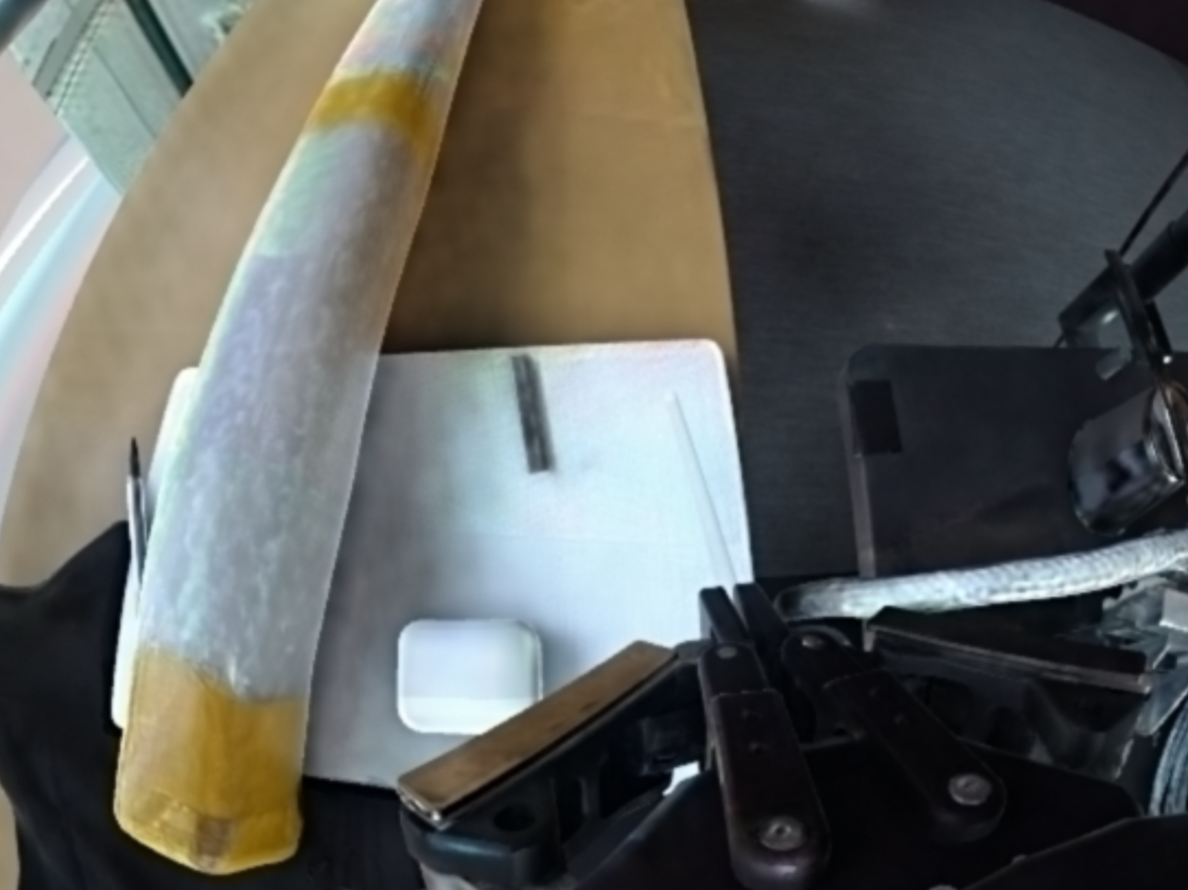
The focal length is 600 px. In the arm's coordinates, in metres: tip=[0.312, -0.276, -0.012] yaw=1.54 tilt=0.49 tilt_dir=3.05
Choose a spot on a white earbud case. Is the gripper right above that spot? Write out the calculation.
White earbud case: pixel (491, 692)
Going straight down, the gripper lands at: (687, 628)
Gap right in the picture ≈ -0.073 m
Gap up in the picture ≈ -0.021 m
Picture right, in the arm's axes = (cos(yaw), sin(yaw)) = (cos(1.54), sin(1.54)) = (0.031, 1.000)
Picture up, in the arm's axes = (-sin(yaw), cos(yaw)) = (-1.000, 0.031)
Move = gap right × picture right + gap up × picture up = -0.073 × (0.031, 1.000) + (-0.021) × (-1.000, 0.031) = (0.019, -0.074) m
Goal = tip + move = (0.312, -0.276) + (0.019, -0.074) = (0.331, -0.350) m
Length of the move = √(0.019² + (-0.074)²) = 0.076 m
Lined up (within 0.02 m)? 0.076 ≥ 0.02, so no
